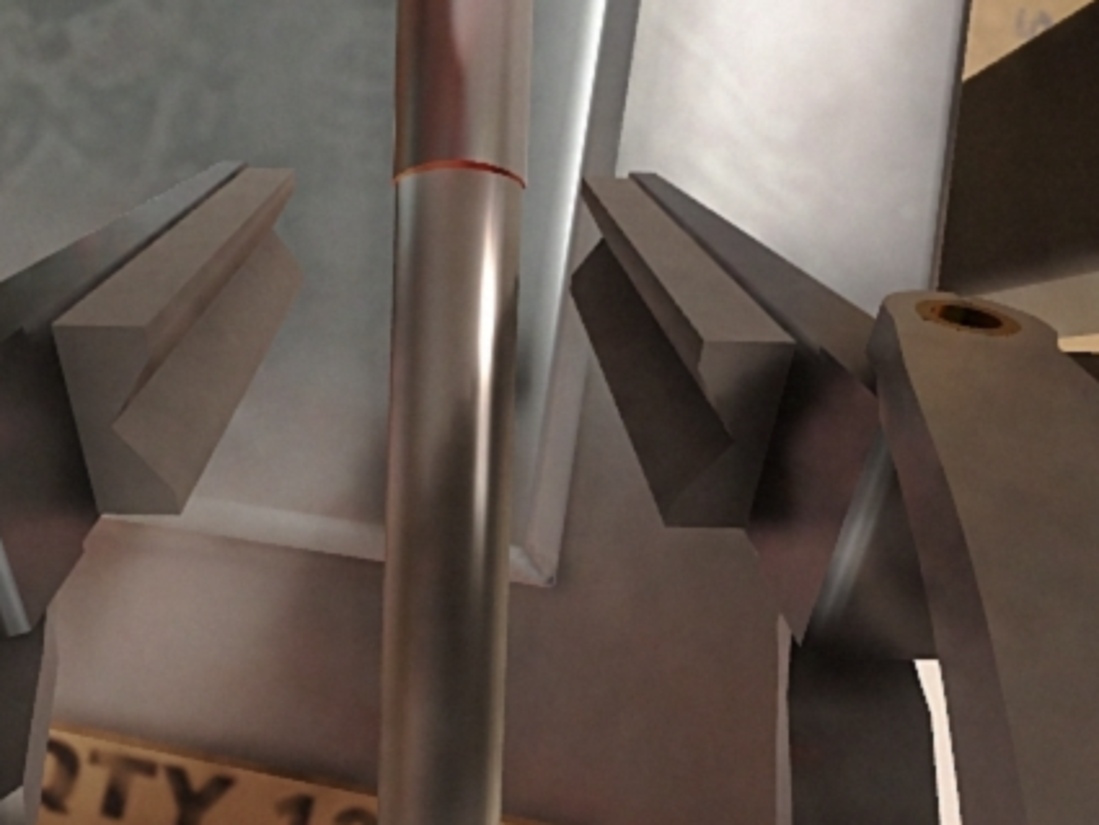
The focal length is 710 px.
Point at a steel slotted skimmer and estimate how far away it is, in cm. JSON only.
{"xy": [458, 678], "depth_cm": 9.7}
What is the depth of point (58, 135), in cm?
14.8
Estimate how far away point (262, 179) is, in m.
0.104
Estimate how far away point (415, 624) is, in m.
0.099
